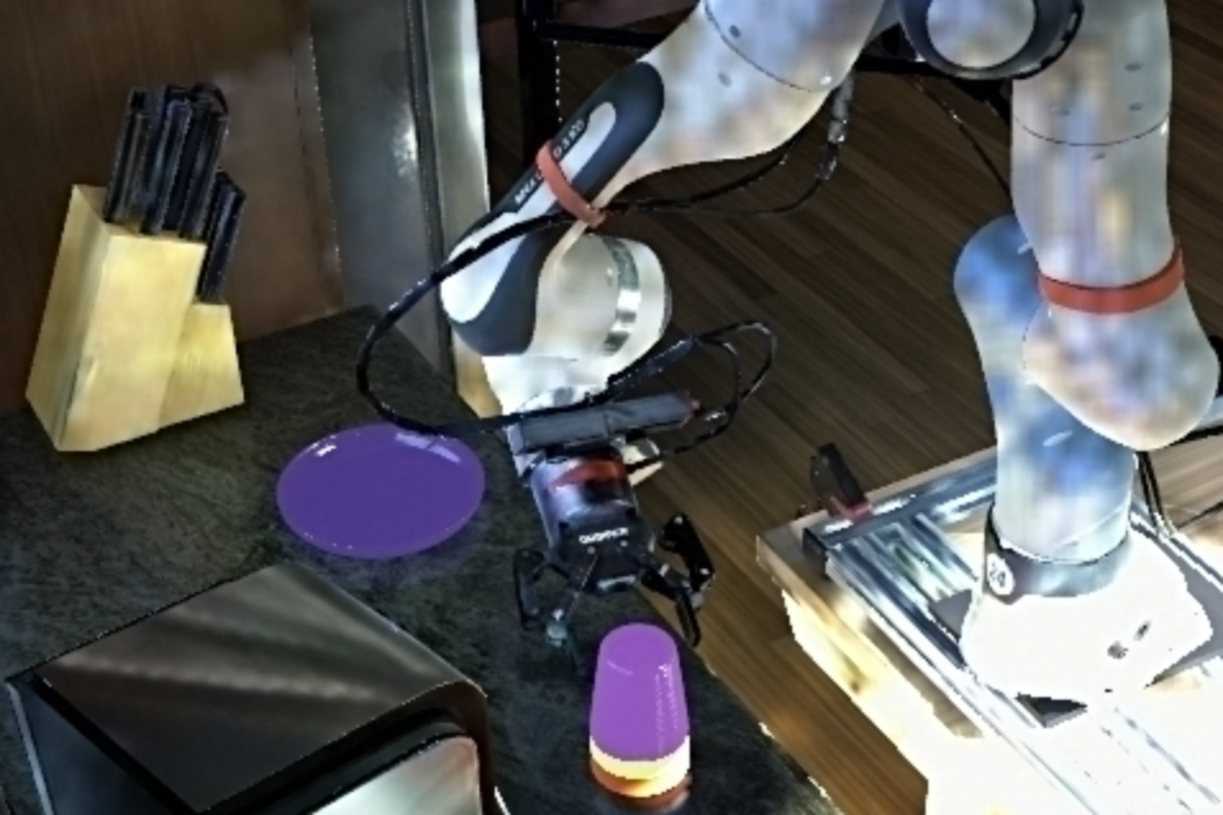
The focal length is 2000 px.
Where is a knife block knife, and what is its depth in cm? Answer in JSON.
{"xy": [208, 160], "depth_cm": 176.9}
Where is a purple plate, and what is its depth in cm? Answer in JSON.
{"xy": [411, 490], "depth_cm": 182.2}
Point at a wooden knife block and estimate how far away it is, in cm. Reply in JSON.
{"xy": [157, 354], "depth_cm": 184.4}
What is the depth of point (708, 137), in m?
1.39
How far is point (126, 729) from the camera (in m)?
1.06
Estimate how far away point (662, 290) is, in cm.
153.8
